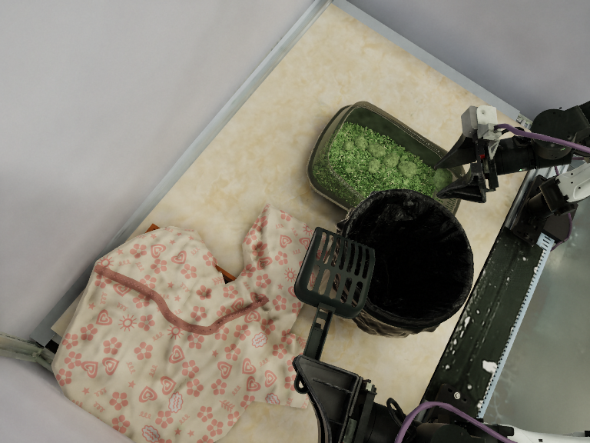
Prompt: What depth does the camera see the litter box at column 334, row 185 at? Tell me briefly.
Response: 104.7 cm.

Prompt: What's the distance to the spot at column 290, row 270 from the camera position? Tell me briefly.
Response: Its depth is about 99.8 cm.

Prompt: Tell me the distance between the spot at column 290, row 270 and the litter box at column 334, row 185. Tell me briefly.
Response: Best guess: 21.0 cm.

